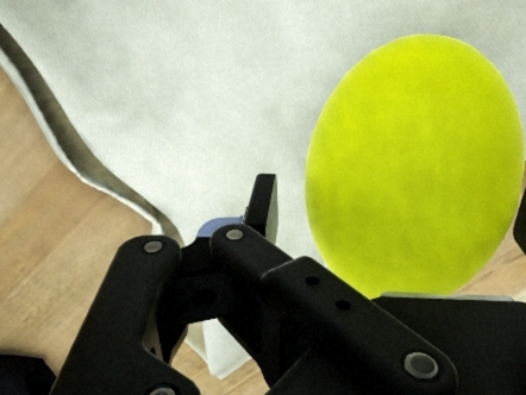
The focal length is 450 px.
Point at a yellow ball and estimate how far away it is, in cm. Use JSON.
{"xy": [418, 169], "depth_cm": 11.6}
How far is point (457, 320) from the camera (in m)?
0.091
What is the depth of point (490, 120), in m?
0.116
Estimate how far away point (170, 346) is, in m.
0.108
